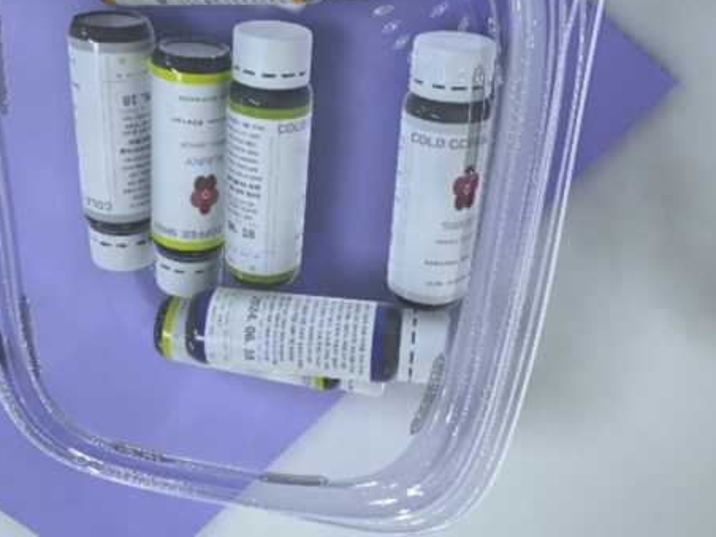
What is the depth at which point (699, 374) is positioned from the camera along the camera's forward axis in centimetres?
25.4

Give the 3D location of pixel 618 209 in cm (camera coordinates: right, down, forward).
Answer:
(7.7, -1.8, 23.2)

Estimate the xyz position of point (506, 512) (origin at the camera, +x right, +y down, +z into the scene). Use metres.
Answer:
(0.057, 0.094, 0.298)

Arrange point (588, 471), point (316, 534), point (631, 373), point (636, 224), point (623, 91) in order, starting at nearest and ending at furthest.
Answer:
1. point (623, 91)
2. point (636, 224)
3. point (631, 373)
4. point (588, 471)
5. point (316, 534)

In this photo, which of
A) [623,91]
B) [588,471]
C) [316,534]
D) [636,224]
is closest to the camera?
[623,91]

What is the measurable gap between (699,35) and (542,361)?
0.112m

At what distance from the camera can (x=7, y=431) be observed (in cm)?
32.6

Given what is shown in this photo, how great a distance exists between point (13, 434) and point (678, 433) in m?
0.265

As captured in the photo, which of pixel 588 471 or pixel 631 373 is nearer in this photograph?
pixel 631 373

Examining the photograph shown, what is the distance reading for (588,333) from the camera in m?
0.254

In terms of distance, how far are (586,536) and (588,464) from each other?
0.035 meters

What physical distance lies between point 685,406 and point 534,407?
1.90 inches

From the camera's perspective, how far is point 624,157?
0.736ft

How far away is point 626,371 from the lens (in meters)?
0.259

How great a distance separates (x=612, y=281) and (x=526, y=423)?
0.064 meters

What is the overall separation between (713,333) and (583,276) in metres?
0.044

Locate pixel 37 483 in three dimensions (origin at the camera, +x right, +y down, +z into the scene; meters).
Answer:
(-0.144, 0.097, 0.339)

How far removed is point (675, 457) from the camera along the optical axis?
0.272 meters

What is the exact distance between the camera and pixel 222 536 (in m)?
0.336

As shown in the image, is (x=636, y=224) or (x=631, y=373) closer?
(x=636, y=224)

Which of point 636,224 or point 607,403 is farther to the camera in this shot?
point 607,403

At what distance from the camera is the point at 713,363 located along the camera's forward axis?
0.251m

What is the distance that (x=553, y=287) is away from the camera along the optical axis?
0.815 ft
